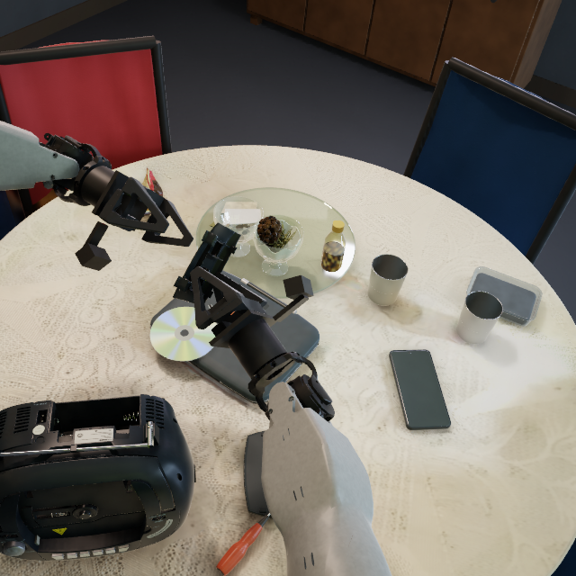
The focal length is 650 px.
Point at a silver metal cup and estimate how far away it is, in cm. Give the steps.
Pixel: (472, 328)
Edges: (465, 341), (490, 293)
Span in pixels = √((490 - 465)² + (341 - 293)²) = 54 px
True span ≈ 10.1 cm
Depth = focal length · true span / span in pixels = 650 · 10.1 / 54 = 121.6 cm
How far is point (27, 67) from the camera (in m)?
1.448
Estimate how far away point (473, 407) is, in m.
1.144
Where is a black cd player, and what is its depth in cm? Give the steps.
Pixel: (111, 475)
Edges: (90, 399), (100, 556)
Span in pixels = √((100 - 90)² + (556 - 399)²) = 157 px
True span ≈ 21.0 cm
Depth = focal length · true span / span in pixels = 650 · 21.0 / 157 = 86.9 cm
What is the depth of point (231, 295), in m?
0.798
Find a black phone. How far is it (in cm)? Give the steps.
Pixel: (419, 364)
Edges: (397, 395), (440, 384)
Span in pixels = √((440 - 397)² + (395 - 384)²) = 44 px
True span ≈ 8.2 cm
Depth = focal length · true span / span in pixels = 650 · 8.2 / 44 = 121.1 cm
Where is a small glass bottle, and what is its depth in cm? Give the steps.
Pixel: (334, 252)
Edges: (324, 244), (345, 248)
Span in pixels = √((345 - 324)² + (248 - 244)²) = 21 px
True span ≈ 4.2 cm
Depth = focal length · true span / span in pixels = 650 · 4.2 / 21 = 130.0 cm
